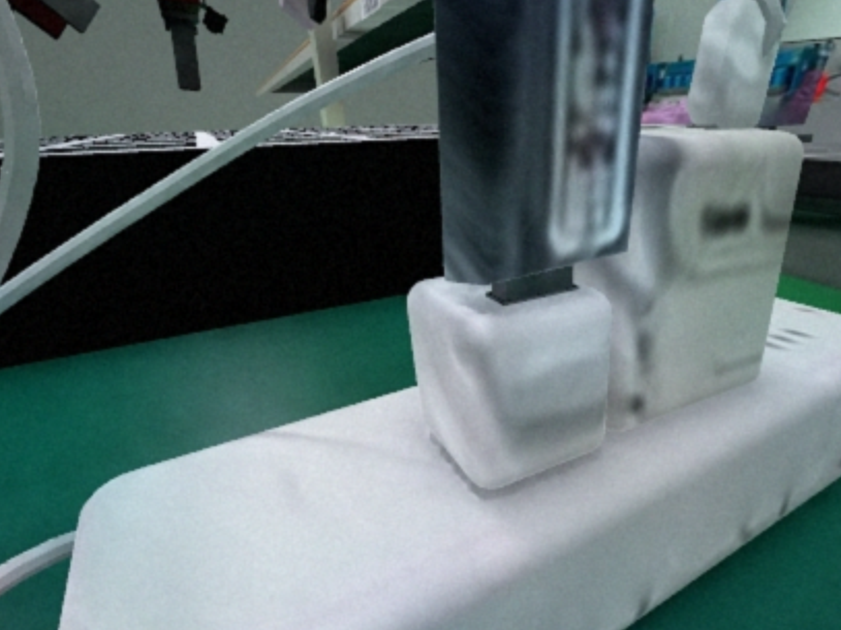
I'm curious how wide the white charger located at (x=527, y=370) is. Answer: 32 millimetres
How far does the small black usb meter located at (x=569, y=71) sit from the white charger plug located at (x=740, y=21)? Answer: 47 millimetres
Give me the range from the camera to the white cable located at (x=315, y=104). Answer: 109 millimetres
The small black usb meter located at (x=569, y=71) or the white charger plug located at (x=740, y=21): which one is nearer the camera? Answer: The small black usb meter
